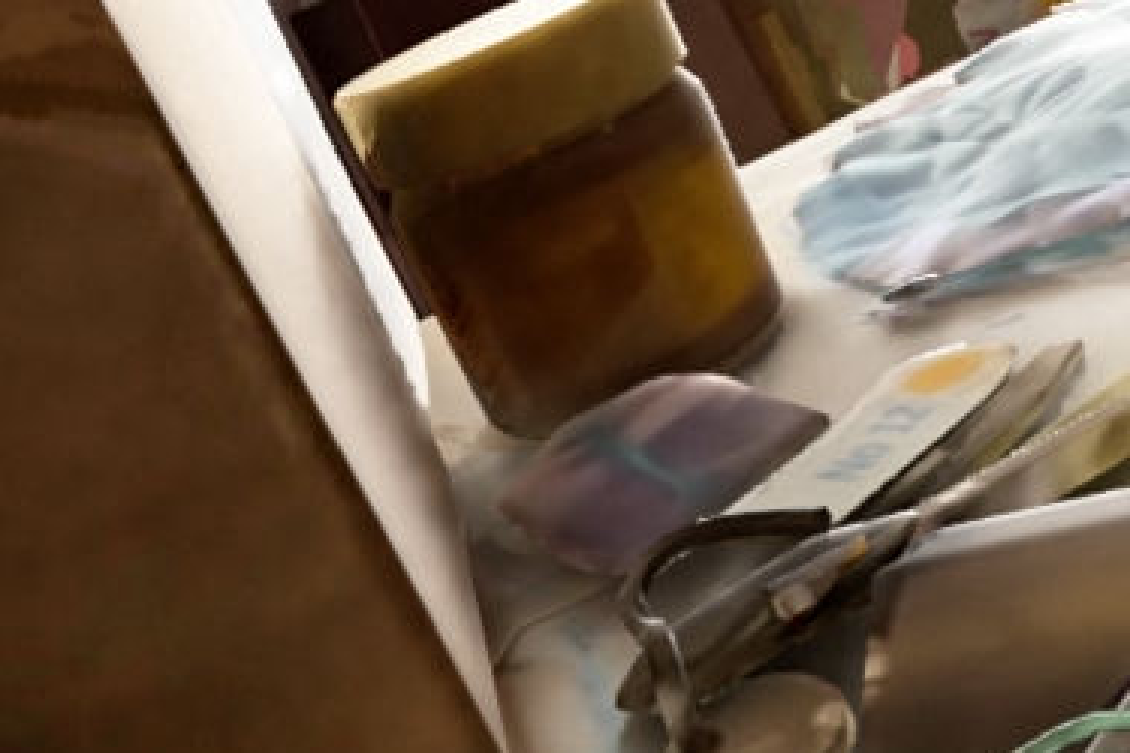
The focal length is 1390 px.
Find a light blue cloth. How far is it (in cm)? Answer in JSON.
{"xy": [1056, 112], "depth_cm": 31.9}
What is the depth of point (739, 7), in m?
0.980
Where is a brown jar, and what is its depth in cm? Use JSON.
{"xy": [592, 224], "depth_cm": 27.1}
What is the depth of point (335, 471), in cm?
16.9
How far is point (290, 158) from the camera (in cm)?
25.3
